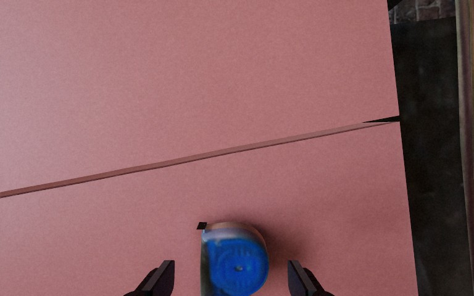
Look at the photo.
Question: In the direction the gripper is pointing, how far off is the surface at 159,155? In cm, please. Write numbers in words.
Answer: Two centimetres.

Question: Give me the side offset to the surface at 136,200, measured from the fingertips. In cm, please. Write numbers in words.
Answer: Left by nine centimetres.

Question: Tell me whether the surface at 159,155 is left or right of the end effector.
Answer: Left.

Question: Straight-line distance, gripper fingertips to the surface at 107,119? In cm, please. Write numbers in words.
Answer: Seventeen centimetres.

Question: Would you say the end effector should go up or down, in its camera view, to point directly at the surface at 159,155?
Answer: Up.

